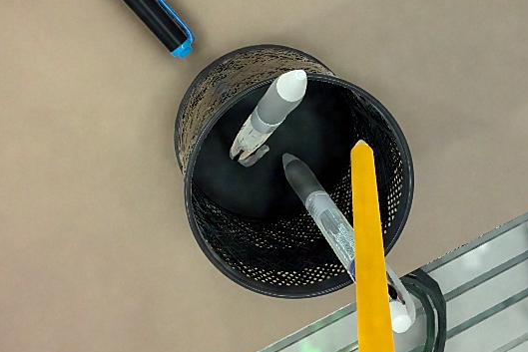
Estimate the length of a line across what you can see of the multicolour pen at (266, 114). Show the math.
Actual size ~ 1.1 cm
Edge pixels: (256, 107), (280, 124)
Apparent size = sqrt((280 - 256)**2 + (124 - 107)**2) = 29 px
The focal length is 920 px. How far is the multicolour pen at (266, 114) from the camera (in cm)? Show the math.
Distance from the camera = focal length * actual size / apparent size = 920 * 1.1 / 29 = 34.9 cm
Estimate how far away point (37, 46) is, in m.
0.39
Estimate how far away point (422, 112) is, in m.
0.43
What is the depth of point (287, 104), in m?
0.29
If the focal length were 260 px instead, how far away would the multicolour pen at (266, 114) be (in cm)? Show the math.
Distance from the camera = focal length * actual size / apparent size = 260 * 1.1 / 29 = 9.9 cm
